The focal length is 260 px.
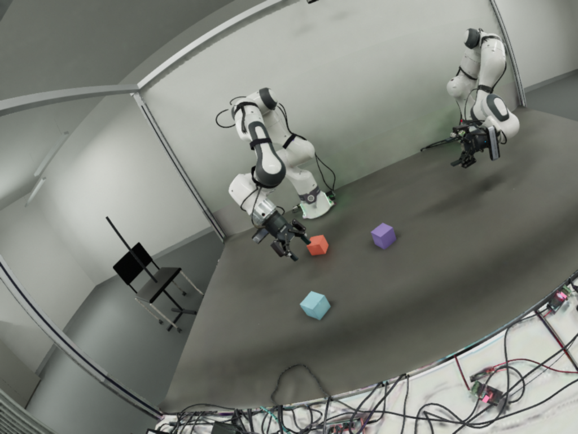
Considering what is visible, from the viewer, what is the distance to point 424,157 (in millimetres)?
1324

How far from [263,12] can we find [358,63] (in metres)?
0.60

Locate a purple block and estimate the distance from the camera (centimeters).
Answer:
(380, 234), 87.2 centimeters

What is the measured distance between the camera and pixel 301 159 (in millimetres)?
1203

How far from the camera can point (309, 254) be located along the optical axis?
1095mm

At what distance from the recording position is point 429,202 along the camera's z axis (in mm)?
972

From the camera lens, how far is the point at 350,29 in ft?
3.70

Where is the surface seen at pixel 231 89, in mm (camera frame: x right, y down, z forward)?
(-321, -716, 1293)

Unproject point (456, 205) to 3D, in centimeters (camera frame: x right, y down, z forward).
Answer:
(66.1, -4.6, 86.1)

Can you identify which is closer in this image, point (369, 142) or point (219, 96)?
point (219, 96)

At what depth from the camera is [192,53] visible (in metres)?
1.19

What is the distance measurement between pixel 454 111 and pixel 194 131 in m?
1.63

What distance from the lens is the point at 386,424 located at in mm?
398

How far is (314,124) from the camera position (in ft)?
4.54

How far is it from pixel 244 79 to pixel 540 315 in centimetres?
159.3

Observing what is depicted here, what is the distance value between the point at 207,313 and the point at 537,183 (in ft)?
4.96

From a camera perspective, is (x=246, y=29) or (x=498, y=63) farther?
(x=246, y=29)

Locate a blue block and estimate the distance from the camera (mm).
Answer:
(318,305), 747 mm

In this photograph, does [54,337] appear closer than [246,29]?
Yes

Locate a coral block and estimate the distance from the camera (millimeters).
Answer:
(319,243), 1026 millimeters
